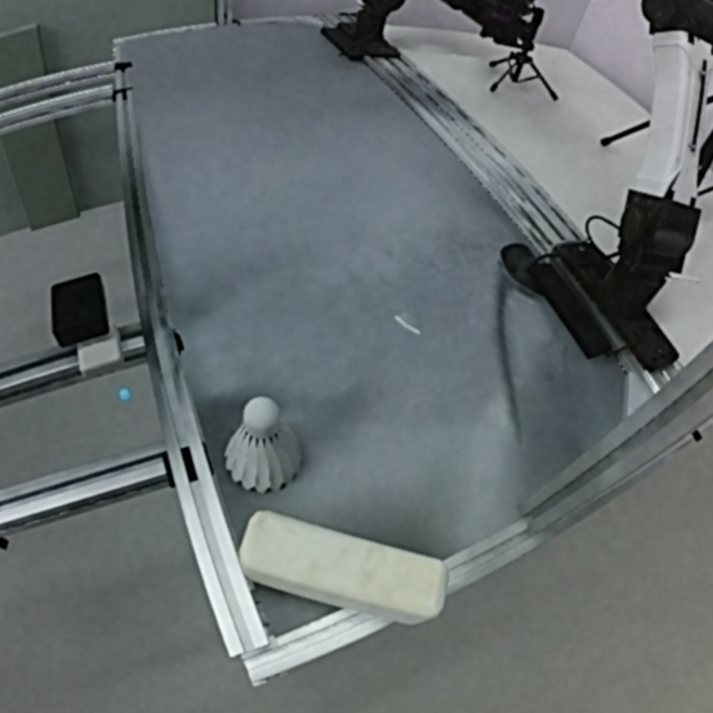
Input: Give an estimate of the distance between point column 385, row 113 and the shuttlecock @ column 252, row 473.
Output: Roughly 66.2 cm.
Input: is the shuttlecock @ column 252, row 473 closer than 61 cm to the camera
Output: Yes
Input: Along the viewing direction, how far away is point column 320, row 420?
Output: Depth: 43.8 cm.
